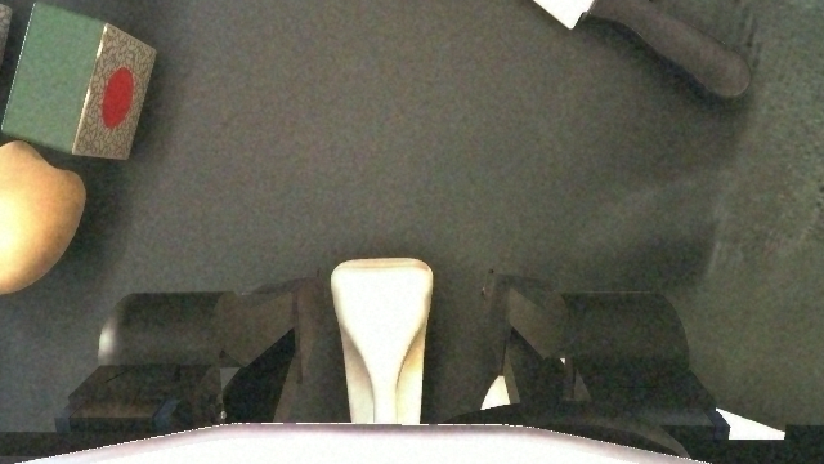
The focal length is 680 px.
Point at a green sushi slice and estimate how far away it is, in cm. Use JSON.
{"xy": [74, 54], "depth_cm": 18.3}
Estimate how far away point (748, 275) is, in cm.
22.5
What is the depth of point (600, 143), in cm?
22.2
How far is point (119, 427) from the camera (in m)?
0.101
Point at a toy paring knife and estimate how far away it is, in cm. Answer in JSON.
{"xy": [646, 23], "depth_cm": 20.8}
